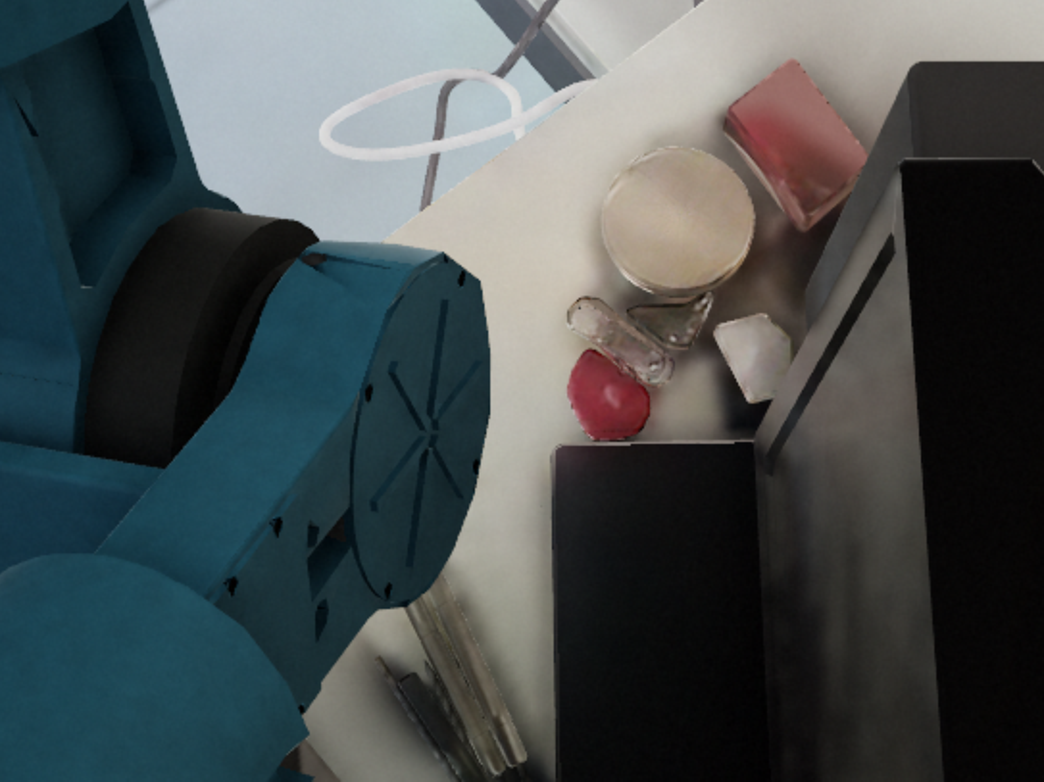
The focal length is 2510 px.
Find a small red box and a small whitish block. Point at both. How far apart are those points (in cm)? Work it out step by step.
Small red box: at (773, 135), depth: about 75.5 cm
Small whitish block: at (760, 375), depth: about 74.2 cm
Gap across the image: about 7.2 cm
Depth gap = 75.5 - 74.2 = 1.3 cm
Total distance = sqrt(gap across the image^2 + depth gap^2) = sqrt(7.2^2 + 1.3^2) = 7.3 cm
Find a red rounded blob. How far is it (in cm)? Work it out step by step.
Location: (616, 392)
Edges: (570, 374), (641, 432)
Apparent size = sqrt((641 - 570)^2 + (432 - 374)^2) = 92 px
Real size: about 2.7 cm
Depth = focal length * real size / apparent size = 2510 * 2.7 / 92 = 73.7 cm
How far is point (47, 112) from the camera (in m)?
0.478
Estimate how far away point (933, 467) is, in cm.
48.7
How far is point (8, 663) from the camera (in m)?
0.390
